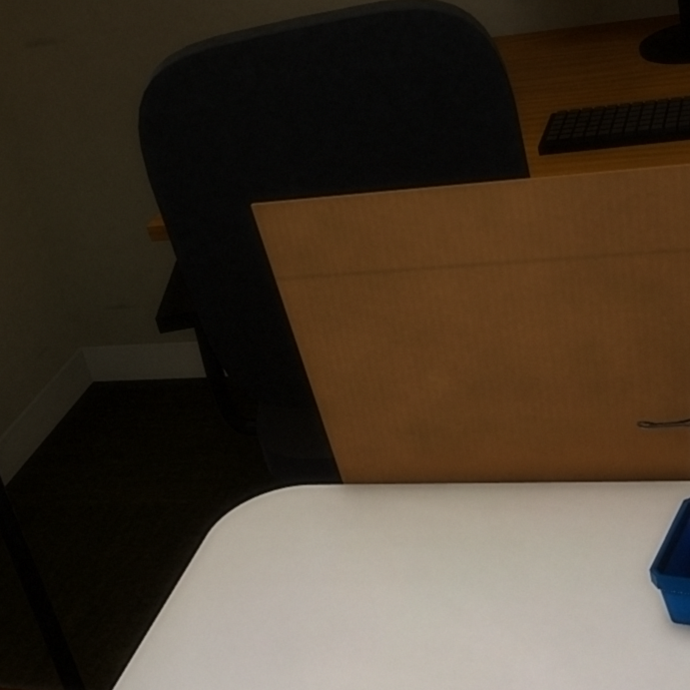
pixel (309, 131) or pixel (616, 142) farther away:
pixel (616, 142)
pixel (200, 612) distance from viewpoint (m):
1.35
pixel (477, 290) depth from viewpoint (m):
1.30
